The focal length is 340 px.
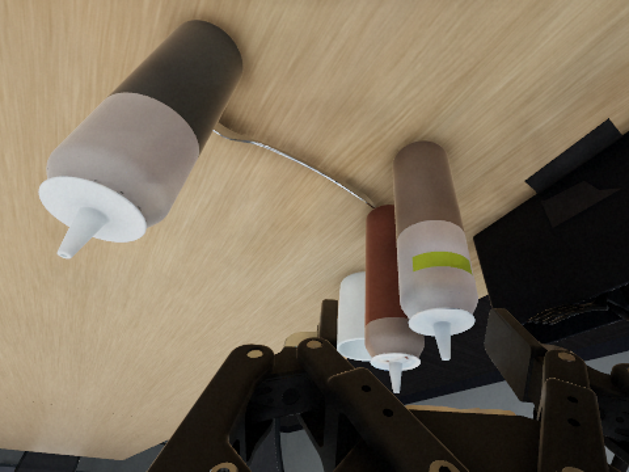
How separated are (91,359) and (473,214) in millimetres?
913

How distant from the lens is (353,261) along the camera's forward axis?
1.388ft

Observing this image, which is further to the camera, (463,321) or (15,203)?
(15,203)

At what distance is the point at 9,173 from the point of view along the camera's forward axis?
0.363 m

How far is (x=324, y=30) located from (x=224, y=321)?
1.656ft

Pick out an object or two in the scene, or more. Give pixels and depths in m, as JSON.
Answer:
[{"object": "squeeze bottle", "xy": [165, 123], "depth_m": 0.161}]

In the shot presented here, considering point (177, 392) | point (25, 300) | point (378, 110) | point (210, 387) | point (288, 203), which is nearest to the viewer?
point (210, 387)

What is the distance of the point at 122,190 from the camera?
0.141 metres

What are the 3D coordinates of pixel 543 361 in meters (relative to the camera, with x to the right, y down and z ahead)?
(0.079, 0.043, 0.110)

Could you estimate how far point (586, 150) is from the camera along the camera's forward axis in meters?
0.262

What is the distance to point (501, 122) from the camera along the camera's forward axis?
0.254 m

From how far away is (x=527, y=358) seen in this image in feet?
0.378

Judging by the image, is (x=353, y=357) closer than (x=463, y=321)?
No

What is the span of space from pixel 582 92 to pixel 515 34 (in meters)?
0.072

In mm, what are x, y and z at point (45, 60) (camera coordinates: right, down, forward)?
(-193, -127, 263)

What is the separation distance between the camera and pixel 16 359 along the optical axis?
89.5cm

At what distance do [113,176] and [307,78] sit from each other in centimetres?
15.9

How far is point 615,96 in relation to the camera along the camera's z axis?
22.7cm
